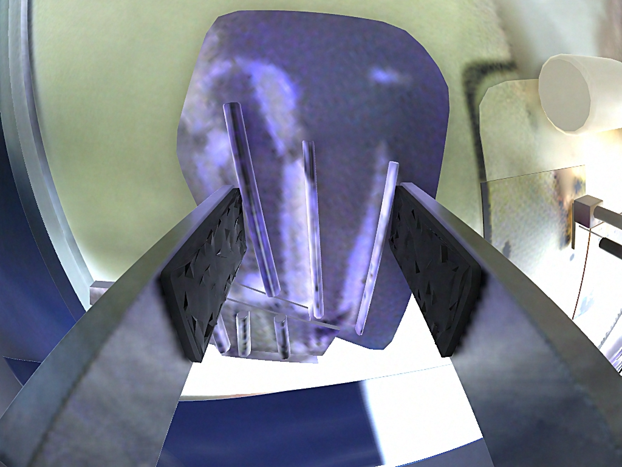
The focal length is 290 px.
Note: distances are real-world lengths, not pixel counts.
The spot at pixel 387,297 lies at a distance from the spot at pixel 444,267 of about two inches.
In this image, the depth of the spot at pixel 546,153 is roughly five inches.
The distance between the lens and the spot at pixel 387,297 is four inches.
